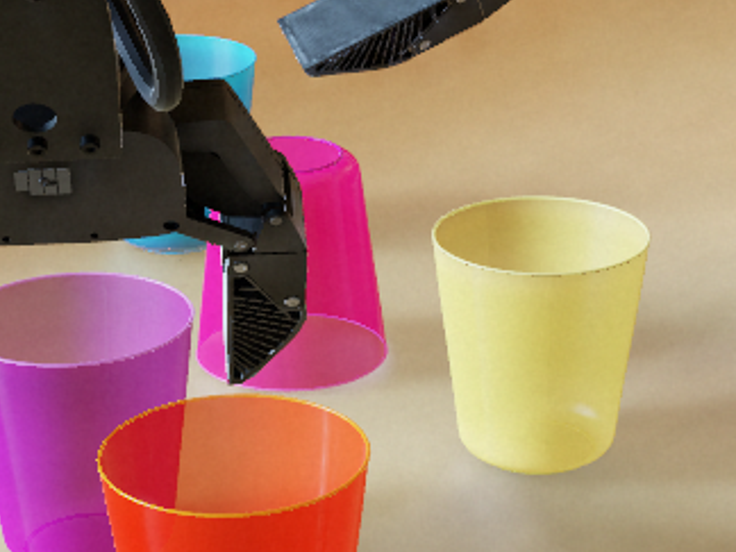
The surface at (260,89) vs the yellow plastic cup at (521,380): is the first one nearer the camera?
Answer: Nope.
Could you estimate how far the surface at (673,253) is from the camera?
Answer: About 39.7 inches.
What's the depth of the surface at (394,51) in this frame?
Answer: About 32.7 inches.
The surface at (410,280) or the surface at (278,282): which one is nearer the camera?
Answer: The surface at (278,282).
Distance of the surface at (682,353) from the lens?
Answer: About 35.6 inches.
